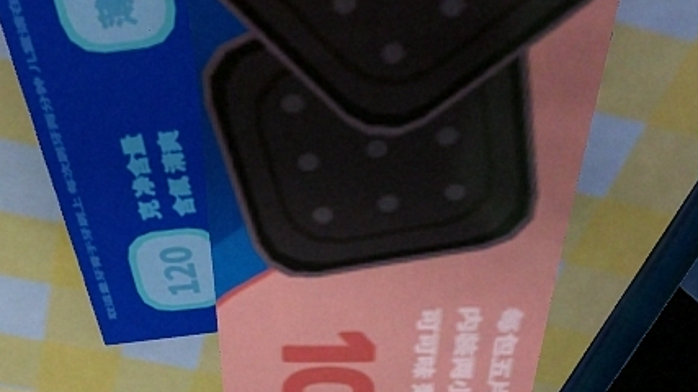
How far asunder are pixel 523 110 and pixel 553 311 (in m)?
0.215

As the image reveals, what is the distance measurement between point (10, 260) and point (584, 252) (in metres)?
0.193

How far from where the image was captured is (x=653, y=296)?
1.025 feet

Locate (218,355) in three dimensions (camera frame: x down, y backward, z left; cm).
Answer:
(5.8, -31.2, 4.8)

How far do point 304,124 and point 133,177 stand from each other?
0.116 m

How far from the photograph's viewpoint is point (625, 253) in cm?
29.9

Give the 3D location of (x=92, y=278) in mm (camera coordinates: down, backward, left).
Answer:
(23, -232, 71)

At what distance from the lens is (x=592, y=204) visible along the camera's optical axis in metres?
0.286

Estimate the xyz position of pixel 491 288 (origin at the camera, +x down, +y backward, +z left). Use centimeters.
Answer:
(1.3, -12.7, -2.0)

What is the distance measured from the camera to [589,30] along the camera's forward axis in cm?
10.4

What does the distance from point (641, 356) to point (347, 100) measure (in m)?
0.438

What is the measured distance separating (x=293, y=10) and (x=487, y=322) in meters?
0.058

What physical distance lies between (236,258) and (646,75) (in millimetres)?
178

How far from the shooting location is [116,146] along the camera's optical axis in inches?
8.23

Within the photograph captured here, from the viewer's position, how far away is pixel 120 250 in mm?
227

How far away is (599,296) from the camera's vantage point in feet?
1.014

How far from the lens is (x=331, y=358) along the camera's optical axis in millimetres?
134

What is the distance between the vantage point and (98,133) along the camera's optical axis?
0.207m
